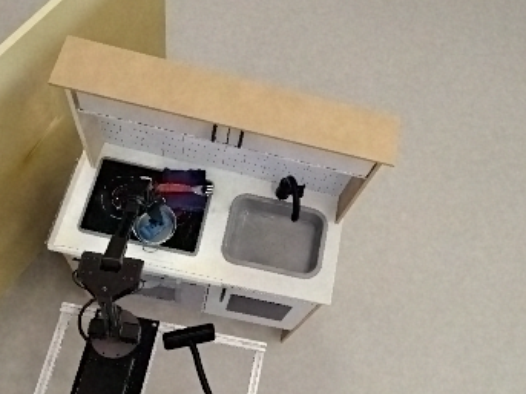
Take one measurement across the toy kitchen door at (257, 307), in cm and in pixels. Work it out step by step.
Real size ≈ 26.3 cm
Edge pixels: (207, 297), (303, 317)
Apparent size = sqrt((303 - 207)^2 + (317 - 297)^2) = 98 px
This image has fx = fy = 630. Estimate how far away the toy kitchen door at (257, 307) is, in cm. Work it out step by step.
Distance from the camera = focal length * real size / apparent size = 630 * 26.3 / 98 = 169.1 cm
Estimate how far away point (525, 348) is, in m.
2.25
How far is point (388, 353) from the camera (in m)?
2.15
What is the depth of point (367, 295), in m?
2.22
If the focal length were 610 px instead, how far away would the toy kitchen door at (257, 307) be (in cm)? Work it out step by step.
Distance from the camera = focal length * real size / apparent size = 610 * 26.3 / 98 = 163.7 cm
